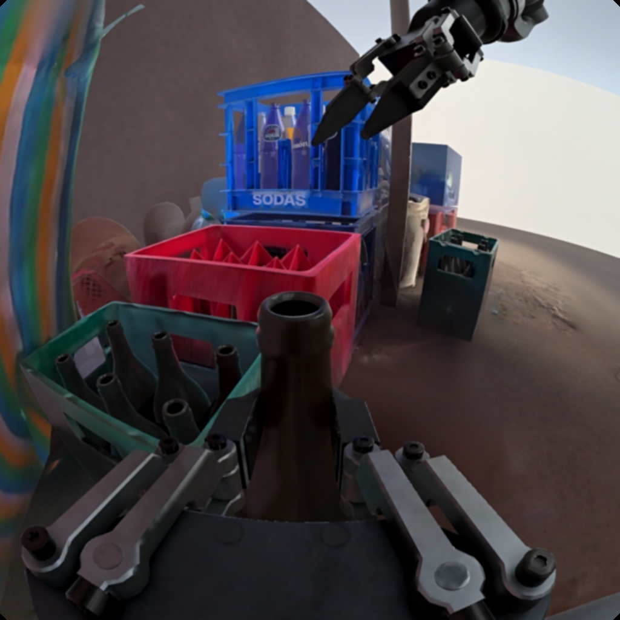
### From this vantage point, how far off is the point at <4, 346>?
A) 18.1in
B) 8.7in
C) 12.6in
B) 8.7in

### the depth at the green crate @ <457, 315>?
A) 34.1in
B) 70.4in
A) 34.1in

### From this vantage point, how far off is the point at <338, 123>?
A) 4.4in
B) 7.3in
B) 7.3in

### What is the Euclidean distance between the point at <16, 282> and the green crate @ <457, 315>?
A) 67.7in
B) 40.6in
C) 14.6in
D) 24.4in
B) 40.6in

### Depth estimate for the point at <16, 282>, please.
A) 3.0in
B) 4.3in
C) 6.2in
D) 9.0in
D) 9.0in

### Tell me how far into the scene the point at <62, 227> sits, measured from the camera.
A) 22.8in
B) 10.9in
B) 10.9in

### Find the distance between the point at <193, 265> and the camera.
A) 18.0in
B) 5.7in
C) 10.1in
A) 18.0in

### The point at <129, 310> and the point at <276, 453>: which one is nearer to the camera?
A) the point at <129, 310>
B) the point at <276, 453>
B) the point at <276, 453>

